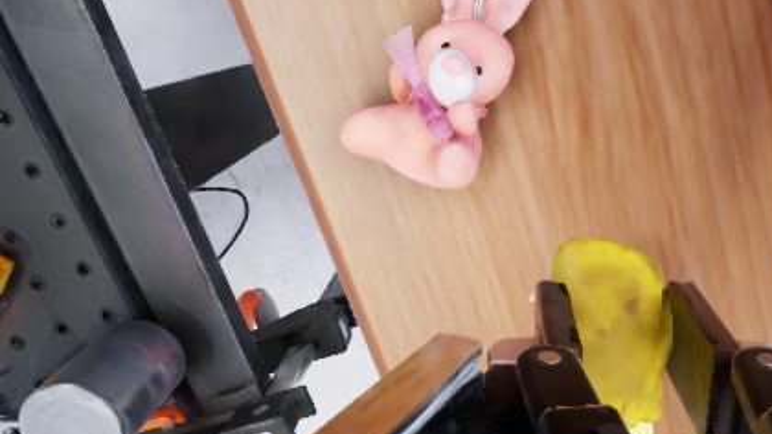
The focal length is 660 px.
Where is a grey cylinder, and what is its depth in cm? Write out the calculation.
Location: (103, 409)
Endpoints: (70, 360), (139, 430)
Span in pixels = sqrt((139 - 70)^2 + (430 - 360)^2) = 98 px
Real span: about 4.2 cm
Depth = focal length * real span / span in pixels = 660 * 4.2 / 98 = 28.3 cm
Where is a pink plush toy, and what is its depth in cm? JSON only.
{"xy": [447, 118], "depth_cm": 23.3}
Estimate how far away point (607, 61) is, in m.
0.254
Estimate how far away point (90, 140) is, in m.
0.312
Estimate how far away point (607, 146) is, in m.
0.264
